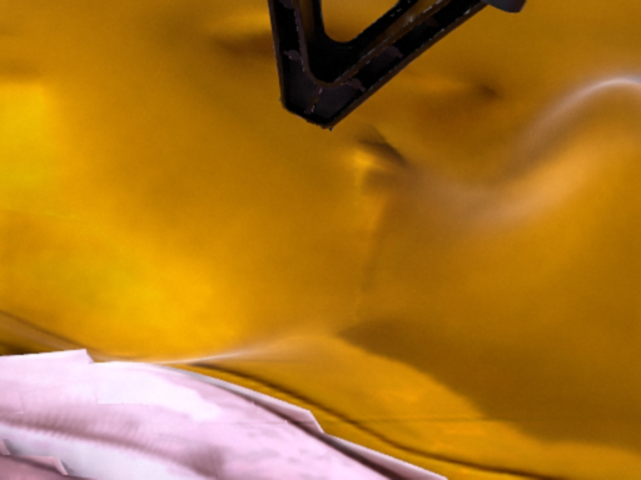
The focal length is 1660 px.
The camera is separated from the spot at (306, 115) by 0.383 meters.
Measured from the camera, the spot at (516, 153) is 0.470 meters away.
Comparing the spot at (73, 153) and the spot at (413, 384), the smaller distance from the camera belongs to the spot at (413, 384).
